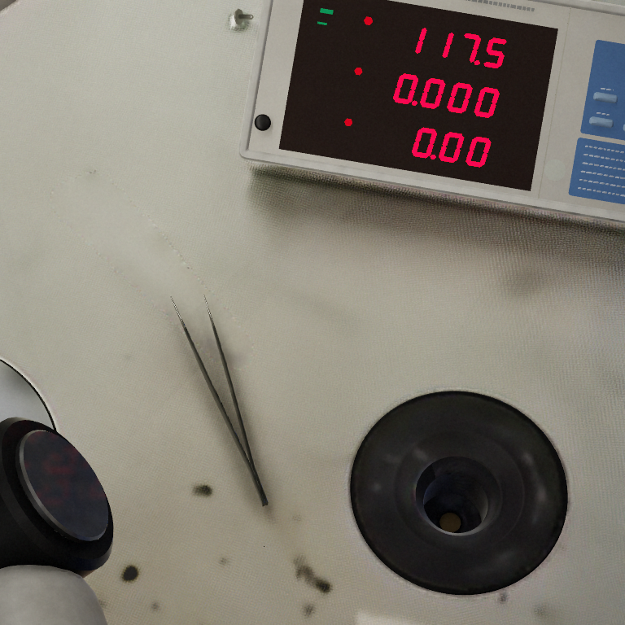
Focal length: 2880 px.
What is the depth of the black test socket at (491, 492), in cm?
132.1
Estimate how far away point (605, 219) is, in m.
1.34
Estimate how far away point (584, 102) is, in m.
1.33
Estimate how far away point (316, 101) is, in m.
1.34
